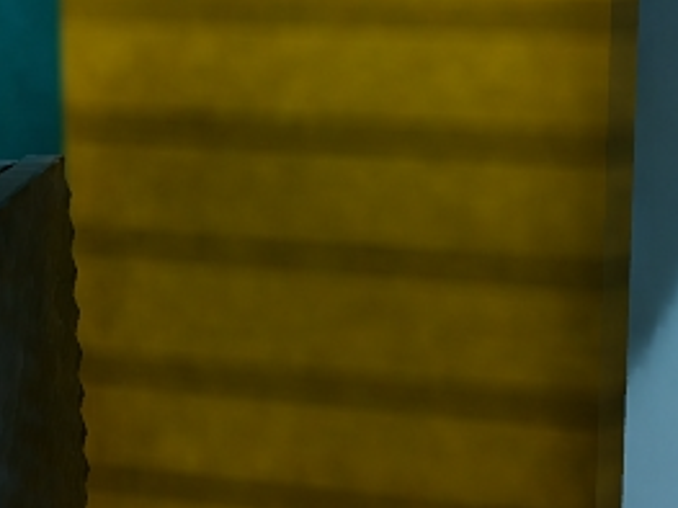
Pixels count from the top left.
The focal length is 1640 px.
0.07 meters: is the spot at column 238, row 9 farther than that from the camera? Return JSON. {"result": true}
What's the depth to the spot at column 125, row 292? In metres, please. Return JSON. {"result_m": 0.094}
For this image, determine the depth of the spot at column 47, row 480. In metres, please. Return JSON. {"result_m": 0.074}
What's the straight distance from the spot at column 586, row 349 over to the spot at column 114, row 416? In metres, please. Return JSON. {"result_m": 0.028}
Determine the distance from the spot at column 612, row 362 to the spot at column 47, row 480. In metres, please. Return JSON. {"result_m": 0.031}
How far away does the spot at column 509, row 313 sit from the point where this was shot? In metres, please. Return JSON. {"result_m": 0.088}
How far is the spot at column 509, row 313 to the spot at column 238, row 9? In metres, please. Return JSON. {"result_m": 0.022}
What's the range from the camera to the spot at column 114, row 416? In metres, please. Return JSON. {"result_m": 0.096}
